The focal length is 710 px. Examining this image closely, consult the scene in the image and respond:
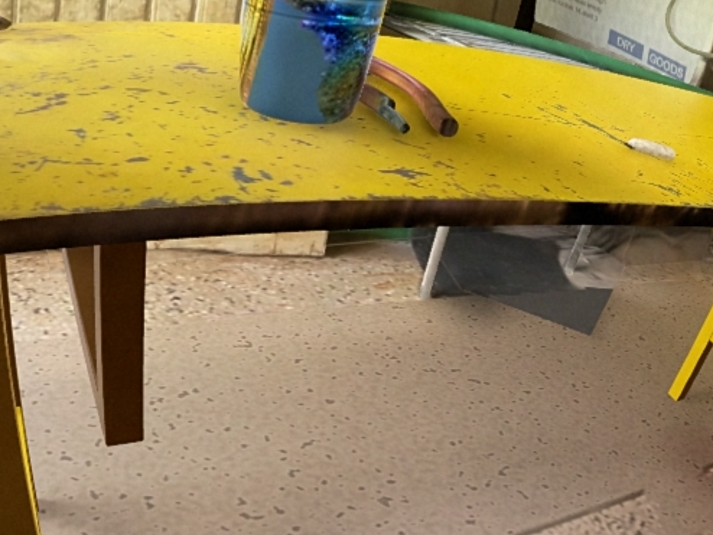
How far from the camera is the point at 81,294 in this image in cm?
50.5

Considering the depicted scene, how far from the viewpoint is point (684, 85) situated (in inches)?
50.31

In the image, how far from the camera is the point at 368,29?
1.167 feet

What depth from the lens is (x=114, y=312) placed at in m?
0.369

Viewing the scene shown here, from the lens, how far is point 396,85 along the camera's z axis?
0.470m

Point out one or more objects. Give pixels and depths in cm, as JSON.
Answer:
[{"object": "green pipe", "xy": [625, 68], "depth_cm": 128.0}, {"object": "blue water bottle", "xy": [322, 35], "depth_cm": 34.3}, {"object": "pliers", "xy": [406, 82], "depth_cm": 45.8}]

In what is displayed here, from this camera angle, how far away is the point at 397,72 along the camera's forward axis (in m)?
0.468

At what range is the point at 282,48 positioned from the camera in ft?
1.142

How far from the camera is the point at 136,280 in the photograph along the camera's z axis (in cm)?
36.6
